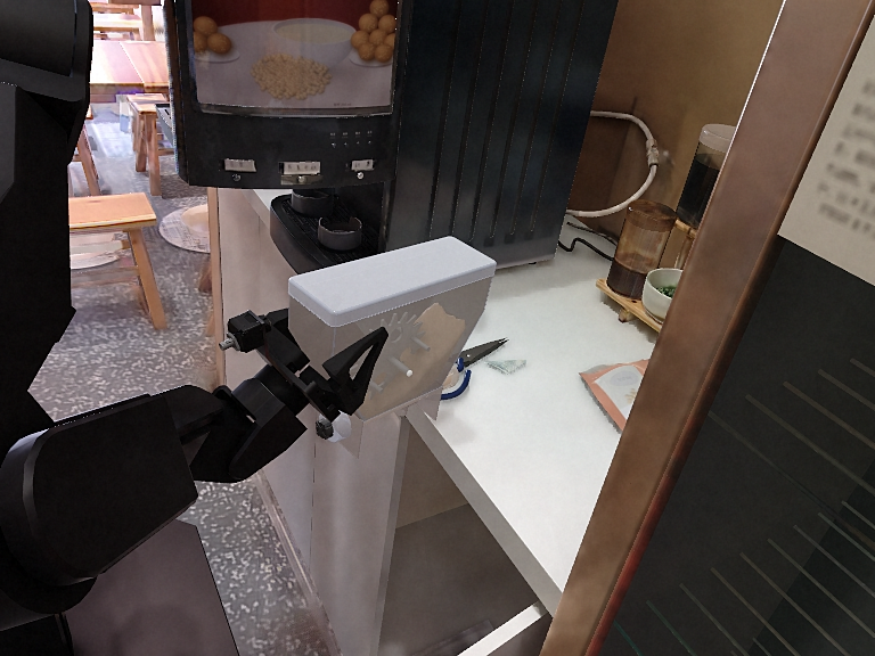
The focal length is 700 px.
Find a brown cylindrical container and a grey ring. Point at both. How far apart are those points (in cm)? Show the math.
Brown cylindrical container: pixel (643, 256), depth: about 112.1 cm
Grey ring: pixel (316, 201), depth: about 120.1 cm
Offset across the image: about 55.0 cm
Depth offset = 120.1 - 112.1 = 8.0 cm
Straight-line distance = sqrt(offset across the image^2 + depth offset^2) = sqrt(55.0^2 + 8.0^2) = 55.6 cm
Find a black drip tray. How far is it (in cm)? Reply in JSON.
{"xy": [286, 229], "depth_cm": 116.8}
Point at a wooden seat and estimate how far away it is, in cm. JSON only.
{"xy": [83, 208], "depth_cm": 233.6}
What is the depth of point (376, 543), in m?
1.176
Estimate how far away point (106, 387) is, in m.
2.224
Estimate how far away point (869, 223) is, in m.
0.343
